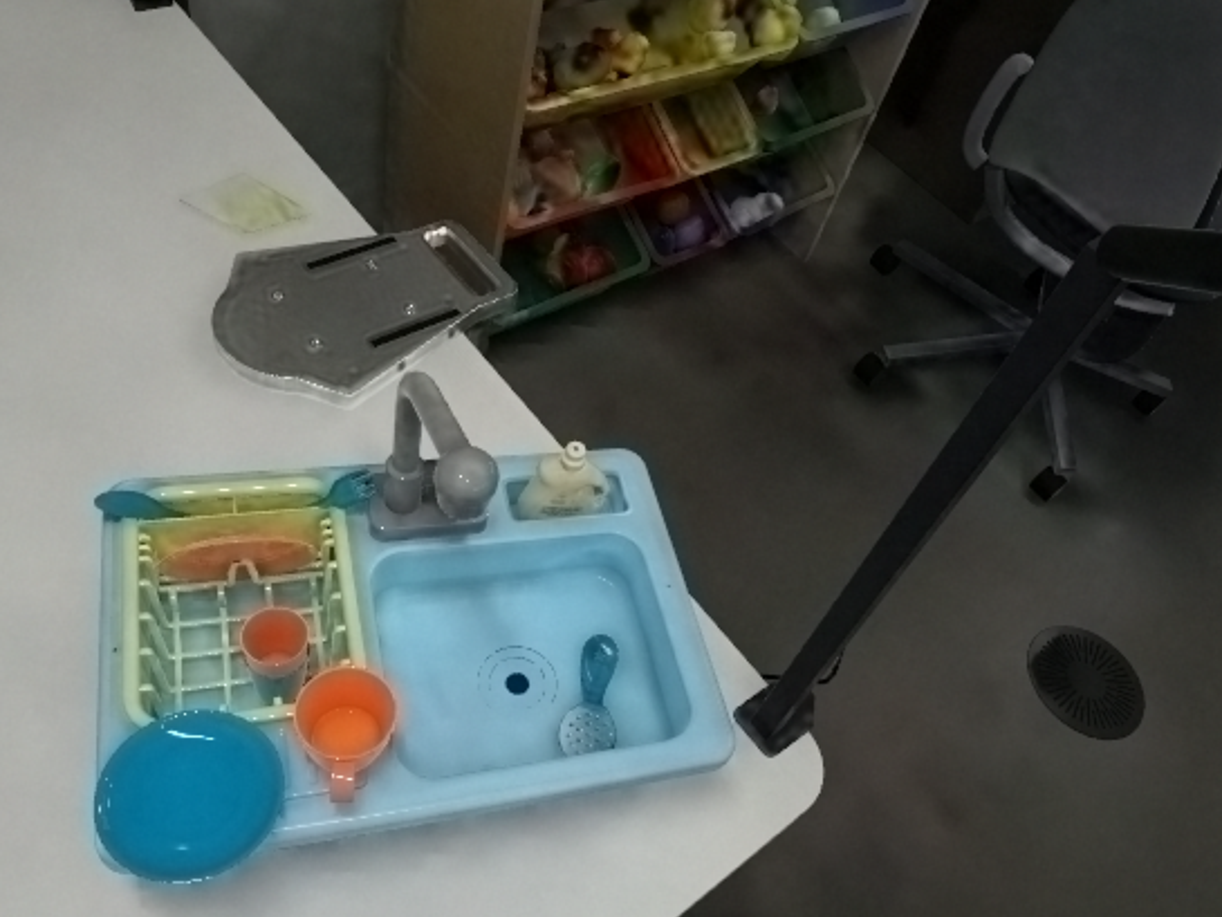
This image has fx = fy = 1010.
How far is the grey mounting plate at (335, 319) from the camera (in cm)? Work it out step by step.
Real span ≈ 28.0 cm
Opposite edges: (215, 343), (515, 296)
Span in pixels = √((515 - 215)² + (343 - 296)²) = 304 px
Distance from the camera = focal length · real span / span in pixels = 1010 · 28.0 / 304 = 93.0 cm
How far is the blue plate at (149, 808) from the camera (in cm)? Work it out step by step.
Real span ≈ 9.9 cm
Opposite edges: (130, 737), (248, 856)
Span in pixels = √((248 - 130)² + (856 - 737)²) = 168 px
Distance from the camera = focal length · real span / span in pixels = 1010 · 9.9 / 168 = 59.5 cm
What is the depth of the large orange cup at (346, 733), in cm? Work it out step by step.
Real span ≈ 5.8 cm
Opposite edges: (295, 704), (380, 753)
Span in pixels = √((380 - 295)² + (753 - 704)²) = 98 px
Distance from the camera = focal length · real span / span in pixels = 1010 · 5.8 / 98 = 59.8 cm
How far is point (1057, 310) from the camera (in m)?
0.433
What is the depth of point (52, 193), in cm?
96.4
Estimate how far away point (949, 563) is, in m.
1.811
